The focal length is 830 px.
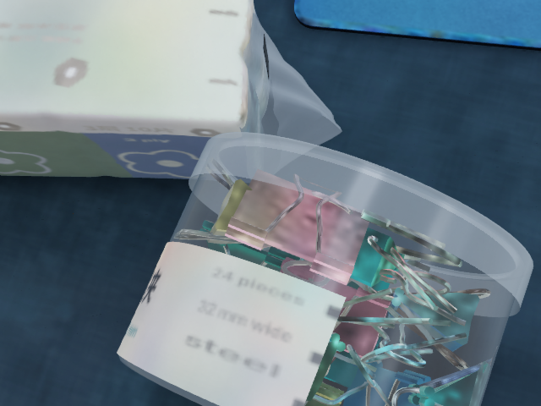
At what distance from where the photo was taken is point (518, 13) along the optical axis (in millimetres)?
300

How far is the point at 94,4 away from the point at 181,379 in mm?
114

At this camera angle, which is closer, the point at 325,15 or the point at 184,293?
the point at 184,293

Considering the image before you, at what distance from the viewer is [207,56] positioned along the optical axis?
228 millimetres

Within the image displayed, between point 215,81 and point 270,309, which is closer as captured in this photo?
point 270,309

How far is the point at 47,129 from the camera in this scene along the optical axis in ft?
0.79

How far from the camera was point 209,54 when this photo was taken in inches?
8.98

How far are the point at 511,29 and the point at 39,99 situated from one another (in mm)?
169

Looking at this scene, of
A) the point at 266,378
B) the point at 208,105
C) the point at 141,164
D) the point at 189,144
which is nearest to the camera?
the point at 266,378

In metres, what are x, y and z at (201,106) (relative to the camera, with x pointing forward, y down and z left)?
(0.223, -0.026, 0.018)

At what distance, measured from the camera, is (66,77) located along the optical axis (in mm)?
229

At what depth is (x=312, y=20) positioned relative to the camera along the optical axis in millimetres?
308

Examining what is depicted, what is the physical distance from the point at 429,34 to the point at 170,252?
0.14 metres

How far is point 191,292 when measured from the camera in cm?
19.4

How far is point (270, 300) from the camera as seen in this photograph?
18.4 centimetres

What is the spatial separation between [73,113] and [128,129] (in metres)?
0.02

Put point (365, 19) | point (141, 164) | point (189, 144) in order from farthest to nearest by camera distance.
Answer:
point (365, 19) → point (141, 164) → point (189, 144)

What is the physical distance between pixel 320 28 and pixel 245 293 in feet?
0.49

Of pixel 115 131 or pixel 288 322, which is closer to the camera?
pixel 288 322

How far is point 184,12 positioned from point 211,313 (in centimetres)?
9.2

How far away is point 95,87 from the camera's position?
22.8cm

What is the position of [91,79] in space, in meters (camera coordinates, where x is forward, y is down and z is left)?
(0.228, -0.034, 0.049)

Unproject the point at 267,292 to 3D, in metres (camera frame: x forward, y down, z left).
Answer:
(0.185, 0.020, 0.001)
